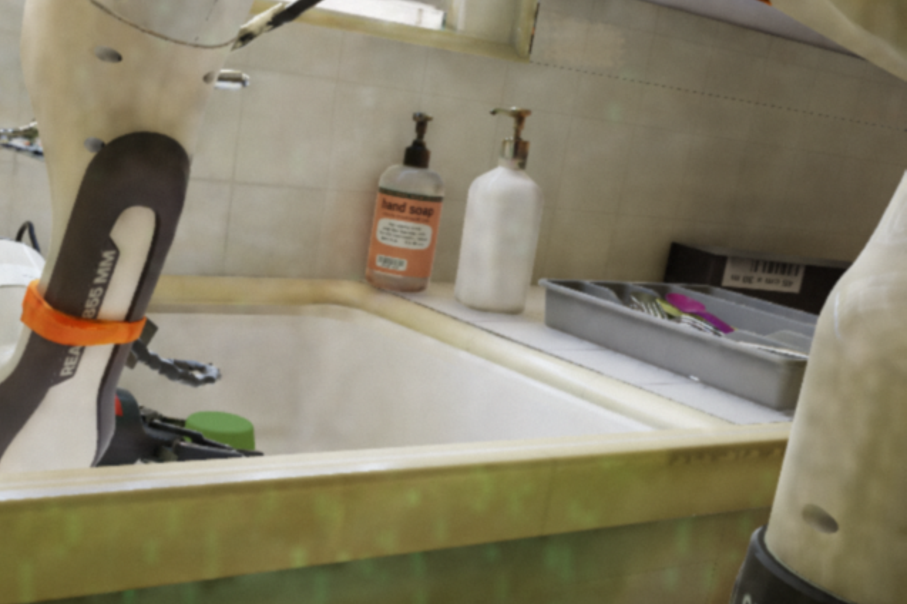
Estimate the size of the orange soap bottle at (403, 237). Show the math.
True span ~ 12.5 cm
Opposite edges: (395, 290), (414, 168)
Span in pixels = sqrt((414 - 395)**2 + (290 - 168)**2) = 123 px
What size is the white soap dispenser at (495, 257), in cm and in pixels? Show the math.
True span ~ 14.3 cm
Opposite edges: (487, 311), (510, 168)
Span in pixels = sqrt((510 - 487)**2 + (311 - 168)**2) = 145 px
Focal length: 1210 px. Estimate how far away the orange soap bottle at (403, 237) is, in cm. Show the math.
Distance from the camera = focal length * true span / span in pixels = 1210 * 12.5 / 123 = 123.0 cm
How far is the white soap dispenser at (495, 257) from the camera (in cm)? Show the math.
Distance from the camera = focal length * true span / span in pixels = 1210 * 14.3 / 145 = 119.3 cm
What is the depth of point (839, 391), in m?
0.355
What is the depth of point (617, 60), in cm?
142.2
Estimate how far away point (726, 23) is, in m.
1.508
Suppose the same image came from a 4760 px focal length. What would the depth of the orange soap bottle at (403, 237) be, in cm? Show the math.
Distance from the camera = focal length * true span / span in pixels = 4760 * 12.5 / 123 = 483.7 cm
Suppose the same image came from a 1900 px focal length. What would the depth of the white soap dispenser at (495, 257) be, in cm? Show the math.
Distance from the camera = focal length * true span / span in pixels = 1900 * 14.3 / 145 = 187.4 cm
